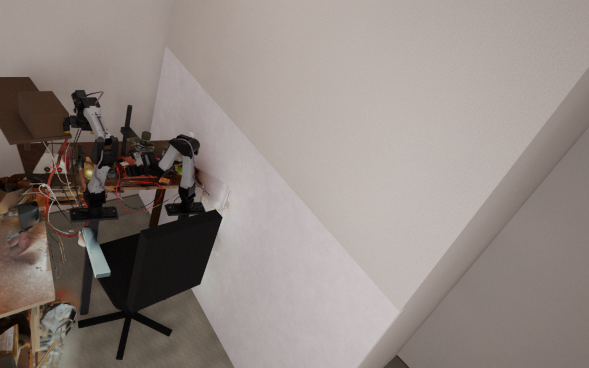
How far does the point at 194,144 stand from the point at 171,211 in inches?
15.73

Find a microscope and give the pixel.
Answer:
(141, 145)

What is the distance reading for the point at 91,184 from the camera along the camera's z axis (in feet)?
6.283

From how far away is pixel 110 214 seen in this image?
6.734 feet

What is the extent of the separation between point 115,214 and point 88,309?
755 millimetres

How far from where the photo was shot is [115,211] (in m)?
2.079

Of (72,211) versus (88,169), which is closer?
(72,211)

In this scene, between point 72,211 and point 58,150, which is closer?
point 72,211

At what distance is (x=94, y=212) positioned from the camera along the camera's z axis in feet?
6.533

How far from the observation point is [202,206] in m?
2.332

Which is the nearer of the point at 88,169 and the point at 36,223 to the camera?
the point at 36,223

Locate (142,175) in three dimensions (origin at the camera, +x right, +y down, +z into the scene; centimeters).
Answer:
(-86.8, -5.1, 236.8)

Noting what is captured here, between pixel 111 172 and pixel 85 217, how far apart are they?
0.351 meters

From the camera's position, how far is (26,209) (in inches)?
71.42

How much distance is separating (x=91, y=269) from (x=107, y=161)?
29.75 inches

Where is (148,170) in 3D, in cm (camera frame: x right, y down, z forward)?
(-78.6, -7.3, 222.9)

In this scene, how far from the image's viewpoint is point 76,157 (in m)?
2.179

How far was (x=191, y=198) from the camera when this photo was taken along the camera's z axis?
224.7 centimetres
